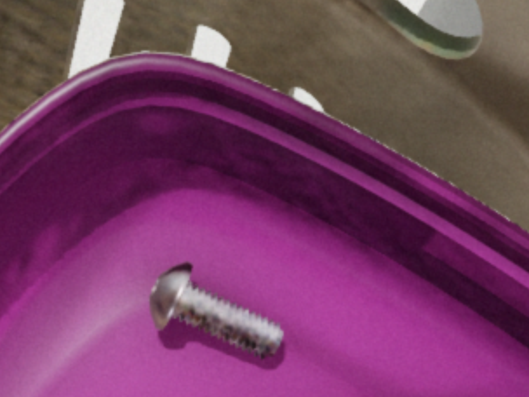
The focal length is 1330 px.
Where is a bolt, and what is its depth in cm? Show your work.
Pixel: (268, 336)
Edge pixels: (151, 289), (279, 326)
Span in the image = √((279 - 151)² + (326 - 289)²) = 133 px
Physical span ≈ 1.9 cm
Depth = focal length · physical span / span in the image = 1330 · 1.9 / 133 = 19.0 cm
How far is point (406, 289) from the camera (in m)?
0.193
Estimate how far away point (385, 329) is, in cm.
19.6
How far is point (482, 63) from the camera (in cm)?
23.4
